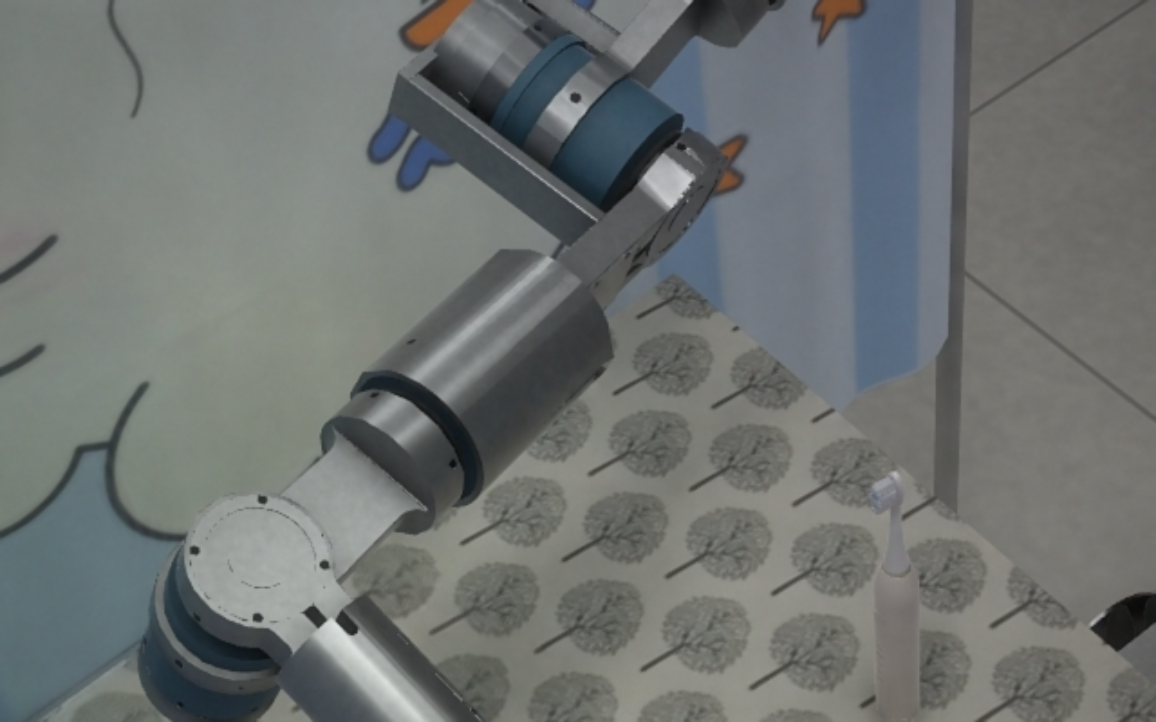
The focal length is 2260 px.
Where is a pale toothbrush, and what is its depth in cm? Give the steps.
Position in the image: (893, 641)
Opposite edges: (874, 642), (919, 641)
Size in the image = √((919 − 874)² + (642 − 641)²) = 45 px
Actual size ≈ 2.3 cm
Distance from the camera = focal length × actual size ÷ size in the image = 2260 × 2.3 ÷ 45 = 115.5 cm
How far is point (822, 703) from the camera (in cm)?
126.6
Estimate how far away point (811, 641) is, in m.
1.293
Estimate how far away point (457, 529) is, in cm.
137.2
